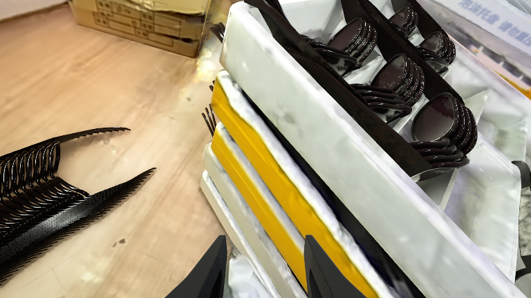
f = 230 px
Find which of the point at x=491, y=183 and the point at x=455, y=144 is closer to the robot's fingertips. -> The point at x=455, y=144
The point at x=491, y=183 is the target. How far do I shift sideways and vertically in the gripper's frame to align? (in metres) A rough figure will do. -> 0.24 meters right / 0.05 meters down
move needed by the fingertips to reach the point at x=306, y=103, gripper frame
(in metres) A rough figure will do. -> 0.03 meters right / 0.05 meters up / 0.08 meters forward
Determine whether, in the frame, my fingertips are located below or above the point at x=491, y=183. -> Below
